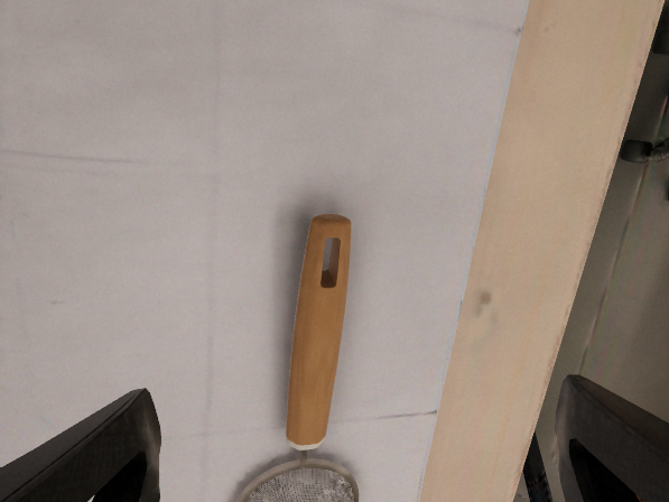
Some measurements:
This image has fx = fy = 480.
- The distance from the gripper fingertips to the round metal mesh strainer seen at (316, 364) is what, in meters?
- The gap is 0.125 metres.
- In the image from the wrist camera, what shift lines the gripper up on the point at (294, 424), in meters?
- 0.028 metres to the left and 0.107 metres down to line up with the point at (294, 424).
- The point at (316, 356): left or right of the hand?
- left
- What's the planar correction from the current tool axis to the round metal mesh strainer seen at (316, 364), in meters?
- The in-plane displacement from the gripper axis to the round metal mesh strainer seen at (316, 364) amounts to 0.016 metres to the left and 0.071 metres down.
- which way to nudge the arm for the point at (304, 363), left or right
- Left, I think.
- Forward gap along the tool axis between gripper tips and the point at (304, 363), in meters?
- 0.102 metres in the pointing direction.
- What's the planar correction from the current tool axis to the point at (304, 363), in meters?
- Aligning the claw with the point at (304, 363) in gripper coordinates takes 0.022 metres to the left and 0.070 metres down.
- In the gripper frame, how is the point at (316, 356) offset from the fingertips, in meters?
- The fingertips will meet the point at (316, 356) after a gripper-frame move of 0.016 metres to the left, 0.066 metres down and 0.102 metres forward.
